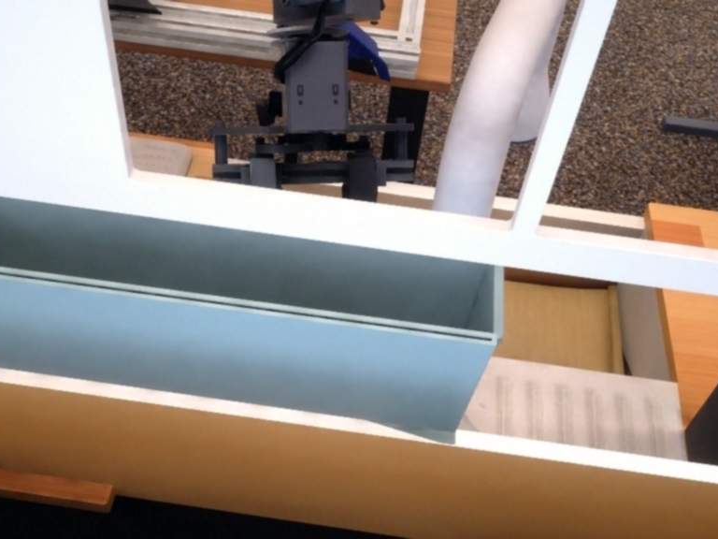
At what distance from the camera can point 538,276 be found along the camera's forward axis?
27.60 inches

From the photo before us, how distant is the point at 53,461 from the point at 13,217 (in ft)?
0.462

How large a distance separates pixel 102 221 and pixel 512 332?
38.1cm

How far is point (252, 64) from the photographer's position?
2.408 feet

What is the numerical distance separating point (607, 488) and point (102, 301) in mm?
245

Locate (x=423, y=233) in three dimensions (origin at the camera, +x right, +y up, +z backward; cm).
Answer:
(2.2, 1.2, -29.3)

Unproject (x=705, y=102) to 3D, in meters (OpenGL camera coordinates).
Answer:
(0.644, 0.310, -1.617)

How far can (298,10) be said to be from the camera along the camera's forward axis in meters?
0.403

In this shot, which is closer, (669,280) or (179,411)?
(669,280)

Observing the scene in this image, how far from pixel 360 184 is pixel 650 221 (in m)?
0.304

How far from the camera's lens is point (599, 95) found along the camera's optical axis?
5.264 ft

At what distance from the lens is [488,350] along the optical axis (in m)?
0.344

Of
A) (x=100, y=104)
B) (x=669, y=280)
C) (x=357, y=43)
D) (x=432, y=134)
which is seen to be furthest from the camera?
(x=432, y=134)

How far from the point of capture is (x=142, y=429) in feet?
1.355

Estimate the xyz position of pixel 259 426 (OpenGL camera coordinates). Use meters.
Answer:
(-0.046, -0.073, -0.397)

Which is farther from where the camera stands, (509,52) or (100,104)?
(509,52)

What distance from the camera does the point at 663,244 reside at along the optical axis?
11.45 inches

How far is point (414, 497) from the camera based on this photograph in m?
0.435

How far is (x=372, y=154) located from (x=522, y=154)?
3.604ft

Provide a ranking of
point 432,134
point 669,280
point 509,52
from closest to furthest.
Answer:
point 669,280 → point 509,52 → point 432,134

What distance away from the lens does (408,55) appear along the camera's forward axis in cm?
71.2

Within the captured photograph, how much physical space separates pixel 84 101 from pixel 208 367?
14.8cm

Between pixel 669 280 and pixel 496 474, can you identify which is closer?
pixel 669 280
